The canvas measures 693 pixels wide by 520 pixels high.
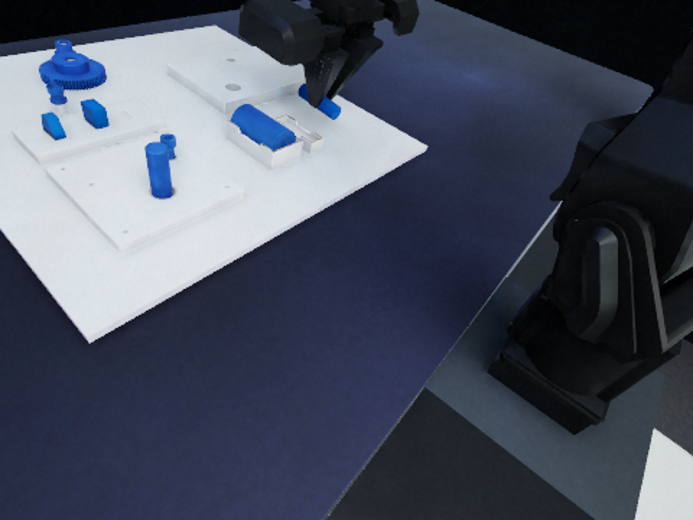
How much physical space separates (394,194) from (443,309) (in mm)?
139

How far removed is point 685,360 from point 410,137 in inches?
63.74

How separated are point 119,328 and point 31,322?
0.165ft

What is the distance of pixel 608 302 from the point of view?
0.20 meters

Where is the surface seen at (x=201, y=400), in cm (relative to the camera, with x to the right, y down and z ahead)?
(-8.2, 7.9, 23.0)

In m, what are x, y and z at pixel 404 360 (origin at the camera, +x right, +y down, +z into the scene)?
(0.038, 0.066, 0.279)

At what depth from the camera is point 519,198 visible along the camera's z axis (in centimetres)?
44.9

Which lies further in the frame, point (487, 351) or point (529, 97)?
point (529, 97)

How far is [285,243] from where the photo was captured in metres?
0.33

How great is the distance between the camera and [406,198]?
0.41m

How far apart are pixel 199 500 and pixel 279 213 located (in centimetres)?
21.5

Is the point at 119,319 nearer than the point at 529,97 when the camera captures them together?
Yes

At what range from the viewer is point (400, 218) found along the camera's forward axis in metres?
0.38

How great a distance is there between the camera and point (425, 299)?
1.053 feet

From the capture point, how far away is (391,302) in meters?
0.31

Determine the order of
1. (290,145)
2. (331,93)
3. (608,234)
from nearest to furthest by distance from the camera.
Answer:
(608,234), (290,145), (331,93)

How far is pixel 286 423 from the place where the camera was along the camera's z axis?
232 millimetres

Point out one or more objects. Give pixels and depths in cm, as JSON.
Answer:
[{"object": "blue peg", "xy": [163, 191], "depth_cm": 31.2}, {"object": "large blue cylinder", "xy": [250, 124], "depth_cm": 38.1}]
